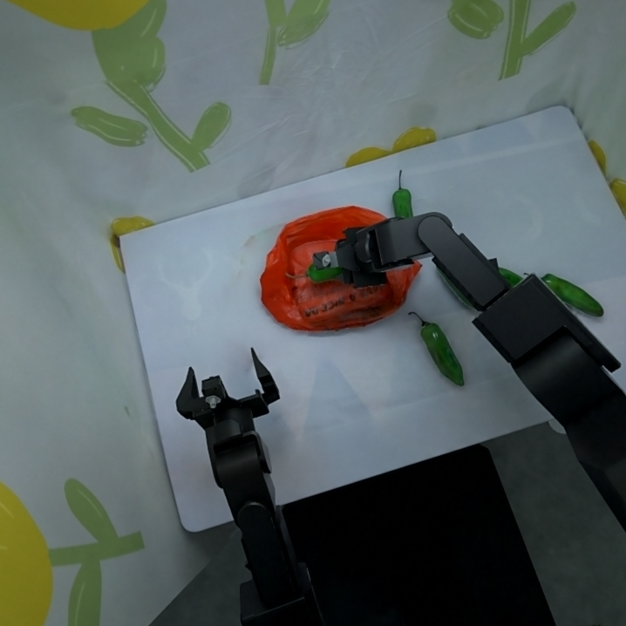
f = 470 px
Q: I'd like to know how much farther pixel (201, 404) is than pixel (601, 461) from where the camera is.
1) 19.7 inches 2) 11.2 inches 3) 6.4 inches
A: 3) 6.4 inches
Q: What distance separates pixel (91, 535) from the camera?
1) 15.4 inches 2) 21.6 inches
A: 2) 21.6 inches
Q: How far is pixel (201, 404) away from pixel (595, 177)?
1) 35.0 inches 2) 23.6 inches
A: 1) 35.0 inches
Q: What is the Euclidean distance between pixel (451, 576) and pixel (401, 226)?
1) 178.0 inches 2) 31.3 inches 3) 99.8 inches 4) 55.9 inches
A: 2) 31.3 inches
Q: Report the point-to-point distance between pixel (601, 461) and pixel (292, 622).
1) 38.5 inches 2) 3.8 inches 3) 8.2 inches 4) 17.8 inches
A: 4) 17.8 inches
Q: Depth of pixel (292, 622) from the viewer?
1) 6.0 inches 2) 9.7 inches 3) 25.5 inches 4) 15.7 inches
A: 3) 25.5 inches
